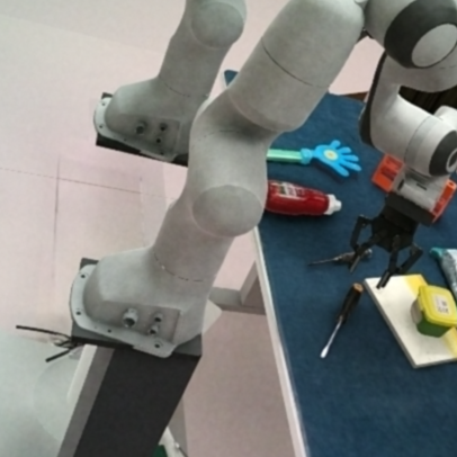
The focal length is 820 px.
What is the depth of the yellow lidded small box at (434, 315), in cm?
155.1
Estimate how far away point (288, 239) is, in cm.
164.5
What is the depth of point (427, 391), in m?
1.480
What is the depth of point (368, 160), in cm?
198.3
